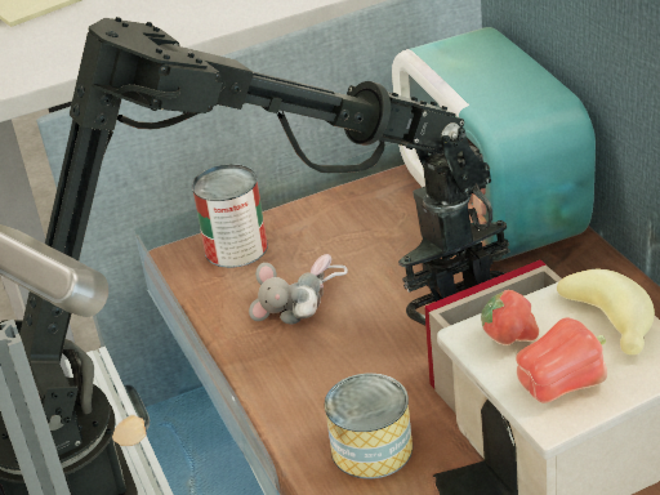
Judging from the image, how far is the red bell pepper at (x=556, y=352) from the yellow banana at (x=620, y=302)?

About 3.3 inches

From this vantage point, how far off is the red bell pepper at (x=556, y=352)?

About 35.3 inches

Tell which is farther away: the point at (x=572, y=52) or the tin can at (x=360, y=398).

The point at (x=572, y=52)

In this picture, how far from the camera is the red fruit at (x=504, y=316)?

About 37.0 inches

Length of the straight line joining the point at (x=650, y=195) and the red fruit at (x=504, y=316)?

About 10.7 inches

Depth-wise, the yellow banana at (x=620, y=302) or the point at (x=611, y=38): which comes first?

The yellow banana at (x=620, y=302)

